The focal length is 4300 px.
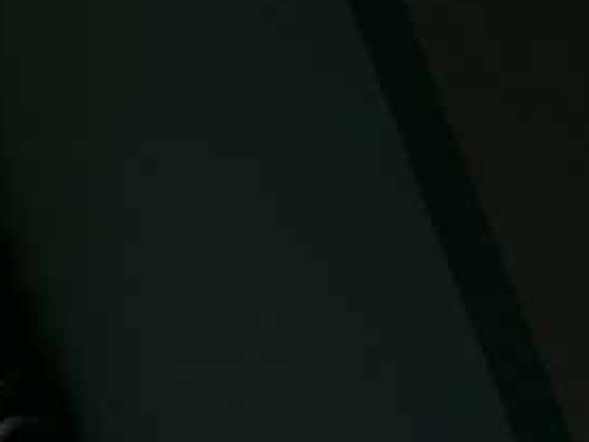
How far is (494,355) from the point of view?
0.945 metres

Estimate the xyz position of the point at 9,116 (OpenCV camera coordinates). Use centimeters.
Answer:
(-10.3, -3.8, 155.6)

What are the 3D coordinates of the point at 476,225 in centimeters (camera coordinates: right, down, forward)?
(4.1, 0.1, 95.9)

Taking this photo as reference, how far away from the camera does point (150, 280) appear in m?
1.350

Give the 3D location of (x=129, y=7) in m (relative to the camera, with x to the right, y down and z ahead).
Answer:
(-0.048, -0.062, 1.260)

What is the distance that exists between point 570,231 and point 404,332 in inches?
58.64

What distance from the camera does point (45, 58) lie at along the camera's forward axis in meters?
1.438

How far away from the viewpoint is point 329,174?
105.0cm

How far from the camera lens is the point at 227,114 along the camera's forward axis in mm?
1157

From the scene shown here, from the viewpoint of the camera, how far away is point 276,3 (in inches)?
41.69

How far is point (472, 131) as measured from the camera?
8.281 feet

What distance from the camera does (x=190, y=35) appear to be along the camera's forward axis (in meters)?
1.178

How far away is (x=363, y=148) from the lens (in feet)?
3.302
